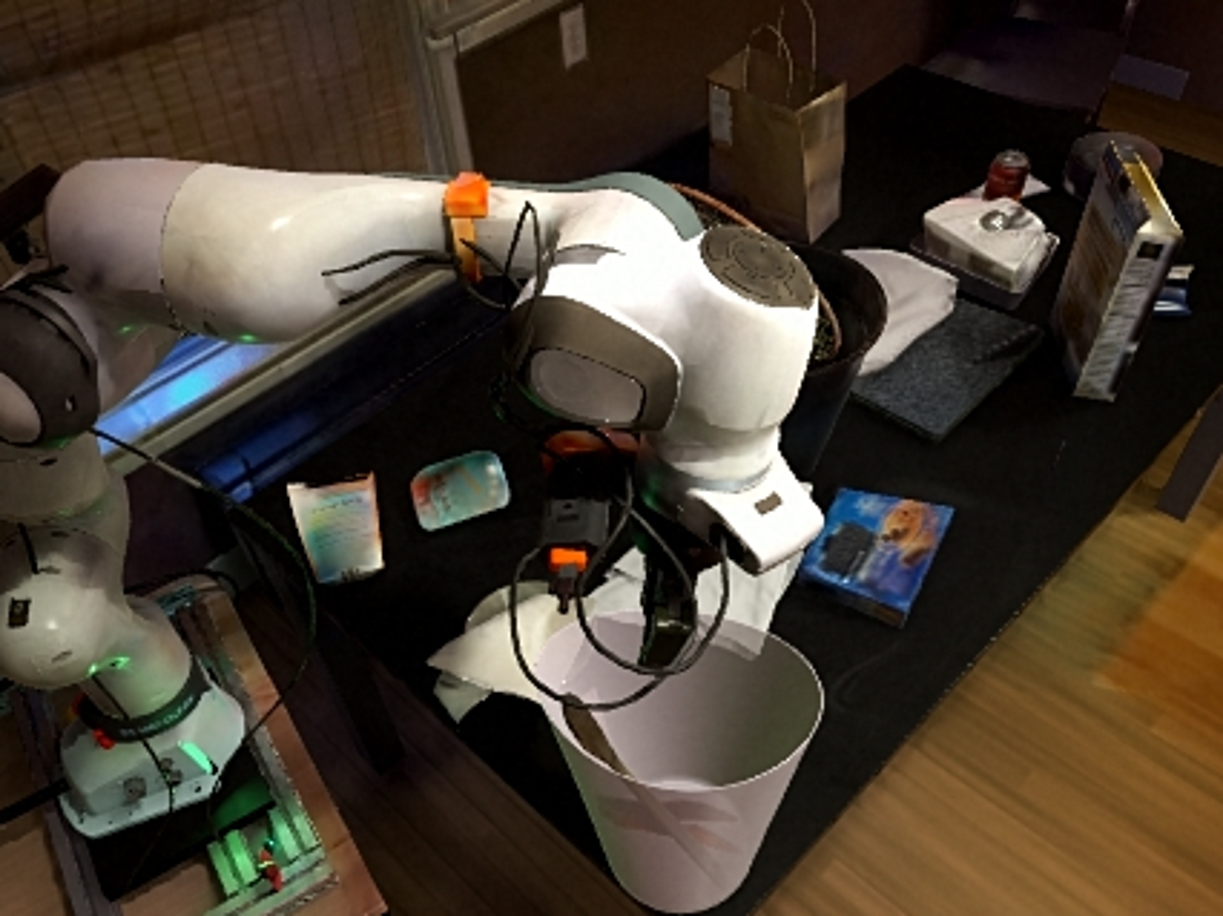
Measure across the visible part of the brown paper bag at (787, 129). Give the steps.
Physical size: about 22.7 cm
Opposite edges: (709, 129), (844, 129)
Size in pixels = 844 - 709 = 135 px
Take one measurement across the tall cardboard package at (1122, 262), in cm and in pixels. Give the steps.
Physical size: about 31.5 cm
Opposite edges: (1079, 396), (1150, 175)
Size in pixels = sqrt((1150 - 1079)^2 + (396 - 175)^2) = 232 px
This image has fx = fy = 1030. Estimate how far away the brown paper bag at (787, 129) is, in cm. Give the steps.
Depth = focal length * physical size / size in pixels = 1030 * 22.7 / 135 = 173.2 cm
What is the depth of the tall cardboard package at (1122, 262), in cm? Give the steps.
Depth = focal length * physical size / size in pixels = 1030 * 31.5 / 232 = 139.8 cm
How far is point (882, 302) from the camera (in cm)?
130.9
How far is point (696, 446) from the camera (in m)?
0.62
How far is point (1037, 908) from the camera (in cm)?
182.2
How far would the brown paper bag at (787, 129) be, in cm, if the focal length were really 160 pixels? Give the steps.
Depth = focal length * physical size / size in pixels = 160 * 22.7 / 135 = 26.9 cm
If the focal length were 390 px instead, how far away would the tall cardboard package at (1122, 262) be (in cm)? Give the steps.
Depth = focal length * physical size / size in pixels = 390 * 31.5 / 232 = 53.0 cm
